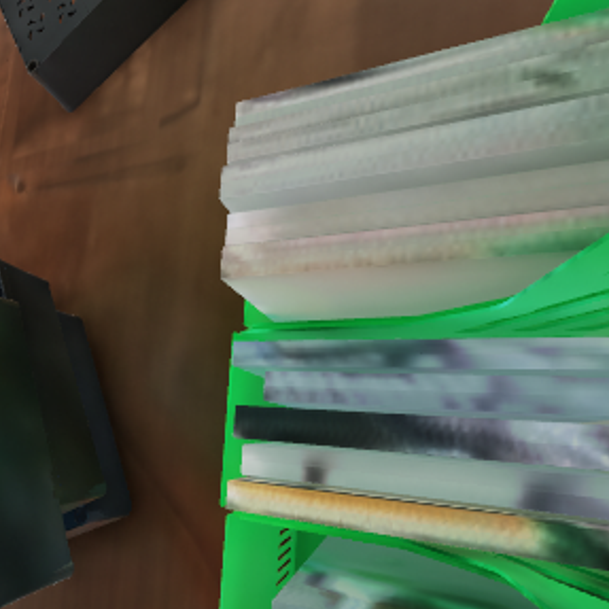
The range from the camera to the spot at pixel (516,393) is 180 mm.
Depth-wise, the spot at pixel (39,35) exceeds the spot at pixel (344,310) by 278 mm.
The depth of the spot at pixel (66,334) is 397 mm.
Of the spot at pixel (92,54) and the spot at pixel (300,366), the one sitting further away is the spot at pixel (92,54).
